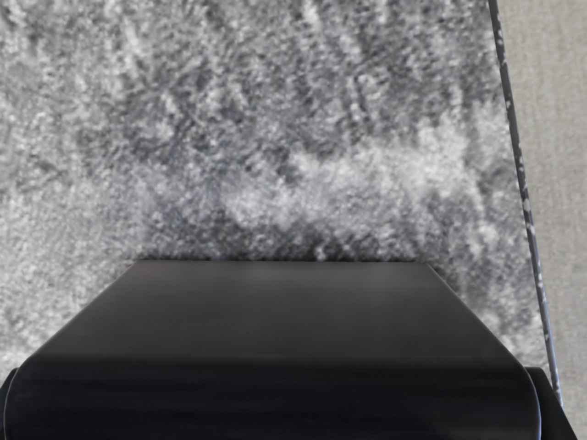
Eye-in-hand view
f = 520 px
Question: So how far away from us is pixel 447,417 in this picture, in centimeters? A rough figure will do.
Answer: 7cm.

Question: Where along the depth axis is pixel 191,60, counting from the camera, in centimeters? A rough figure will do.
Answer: 12cm.

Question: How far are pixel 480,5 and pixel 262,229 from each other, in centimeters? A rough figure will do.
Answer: 7cm.

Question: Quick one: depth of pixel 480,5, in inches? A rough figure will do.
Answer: 4in.

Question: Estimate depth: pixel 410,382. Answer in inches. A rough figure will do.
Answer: 3in.

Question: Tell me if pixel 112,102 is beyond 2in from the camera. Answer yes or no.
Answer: Yes.

